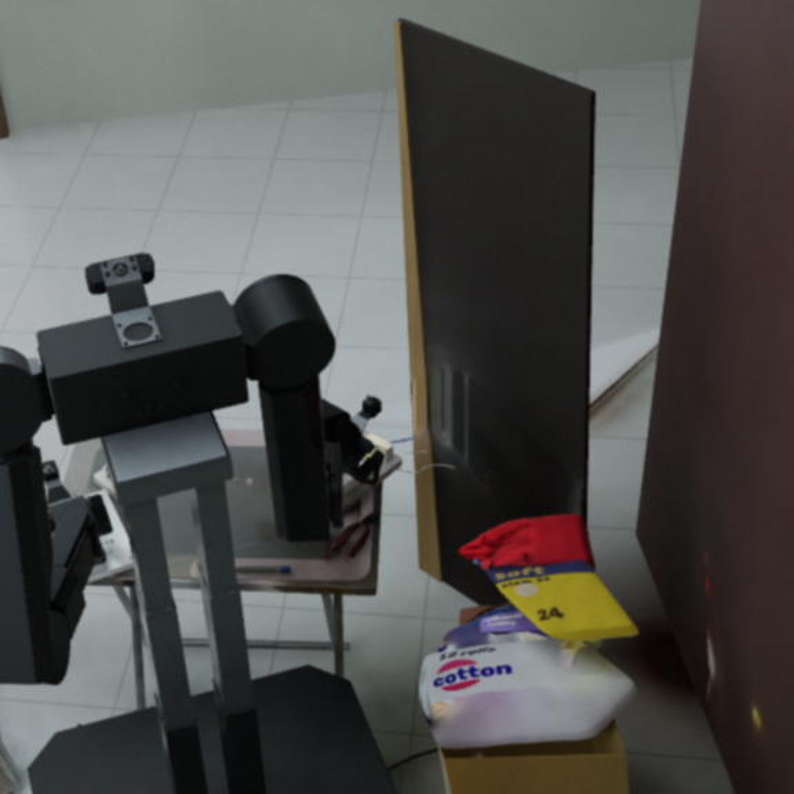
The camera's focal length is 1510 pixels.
(1) Please tell me the depth of the yellow wrapped pack located at (578,600) as seen from the camera. No need to be exact. Write numbers in words.
Solution: Eight feet.
(2) Work out how far the dark panel located at (501,410) is from the white printed plastic bag located at (530,687). No need to be exact. Write numbers in words.
Solution: Two feet.
(3) How long is it, the white printed plastic bag located at (530,687)? No need to be exact. Write numbers in words.
Solution: One foot.
